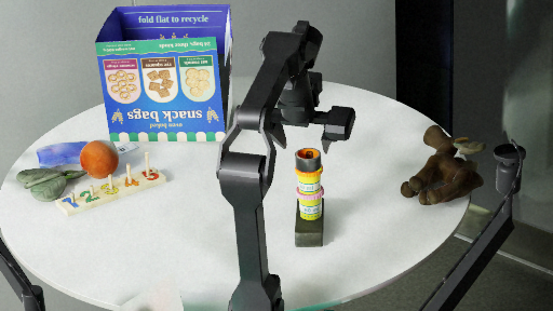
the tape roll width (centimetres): 5
